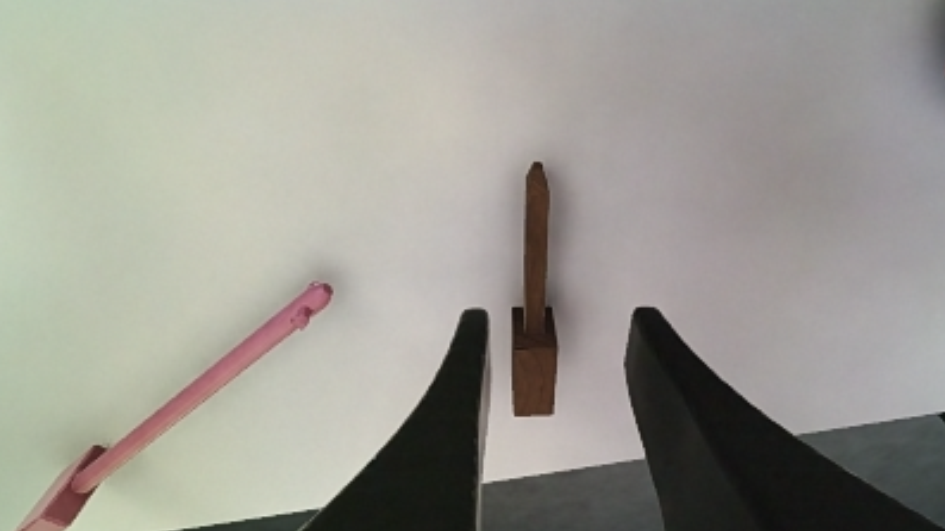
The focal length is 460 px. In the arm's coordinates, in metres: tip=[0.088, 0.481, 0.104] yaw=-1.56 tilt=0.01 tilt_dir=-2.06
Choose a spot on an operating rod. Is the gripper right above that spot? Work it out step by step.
Operating rod: pixel (77, 484)
Going straight down, the gripper lands at: (544, 236)
Error right in the picture ~ -0.179 m
Error up in the picture ~ -0.102 m
Picture right, in the arm's axes = (cos(yaw), sin(yaw)) = (cos(-1.56), sin(-1.56)) = (0.011, -1.000)
Picture up, in the arm's axes = (-sin(yaw), cos(yaw)) = (1.000, 0.011)
Move = error right * picture right + error up * picture up = -0.179 * (0.011, -1.000) + (-0.102) * (1.000, 0.011) = (-0.104, 0.178) m
Goal = tip + move = (0.088, 0.481) + (-0.104, 0.178) = (-0.016, 0.659) m
Length of the move = sqrt((-0.104)**2 + 0.178**2) = 0.206 m
Lined up (within 0.02 m)? 0.206 >= 0.02, so no
